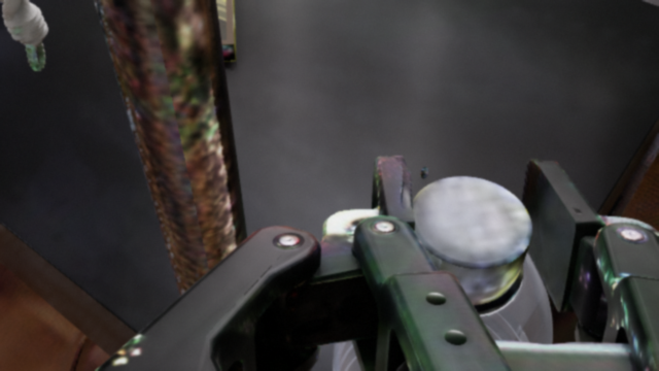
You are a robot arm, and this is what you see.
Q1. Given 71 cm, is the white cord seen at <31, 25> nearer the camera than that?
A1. yep

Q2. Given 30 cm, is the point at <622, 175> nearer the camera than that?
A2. nope

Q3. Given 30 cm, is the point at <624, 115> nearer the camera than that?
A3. nope

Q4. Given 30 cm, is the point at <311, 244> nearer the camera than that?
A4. yep

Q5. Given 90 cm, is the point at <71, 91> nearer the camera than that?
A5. yep

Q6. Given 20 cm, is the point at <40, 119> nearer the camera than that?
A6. nope

